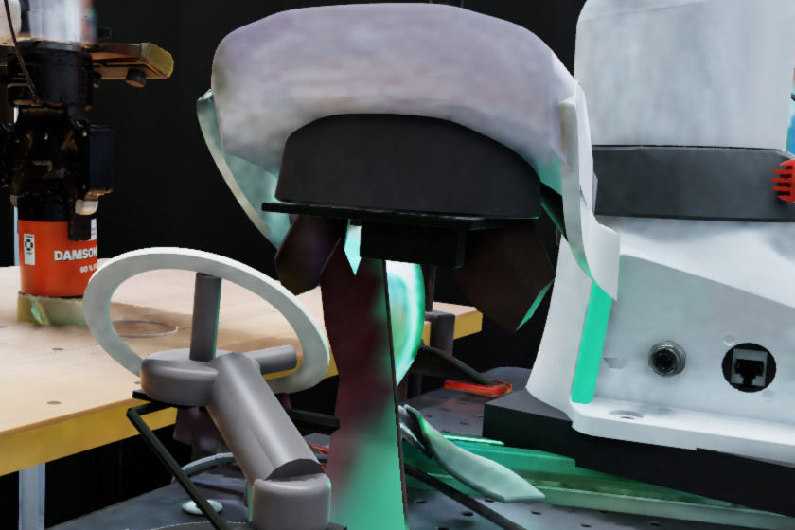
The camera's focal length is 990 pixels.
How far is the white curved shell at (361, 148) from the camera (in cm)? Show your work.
Real size ≈ 17.8 cm
Opposite edges: (198, 121), (597, 188)
Size in pixels = √((597 − 198)² + (188 − 121)²) = 405 px
Depth = focal length × real size / size in pixels = 990 × 17.8 / 405 = 43.5 cm
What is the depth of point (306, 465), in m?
0.33
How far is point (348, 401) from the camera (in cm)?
40.0
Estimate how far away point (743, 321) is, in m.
0.47
